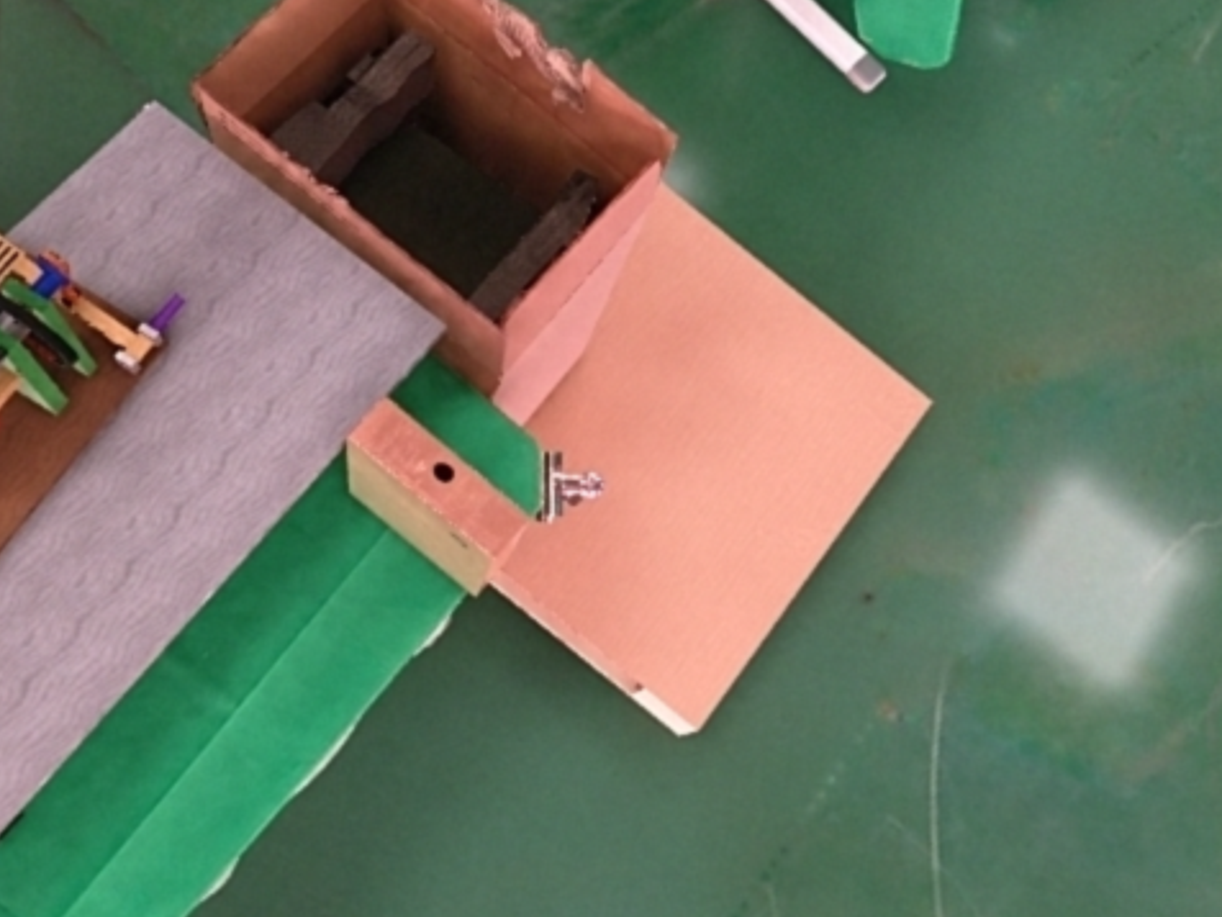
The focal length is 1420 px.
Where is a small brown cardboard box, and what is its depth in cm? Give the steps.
Position in the image: (386, 437)
Edge pixels: (352, 431), (506, 559)
Size in the image = sqrt((506 - 352)^2 + (559 - 431)^2) = 200 px
Actual size ≈ 19.5 cm
Depth = focal length * actual size / size in the image = 1420 * 19.5 / 200 = 138.4 cm
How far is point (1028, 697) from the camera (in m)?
2.36
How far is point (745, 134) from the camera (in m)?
2.55
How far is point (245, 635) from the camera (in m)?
1.46
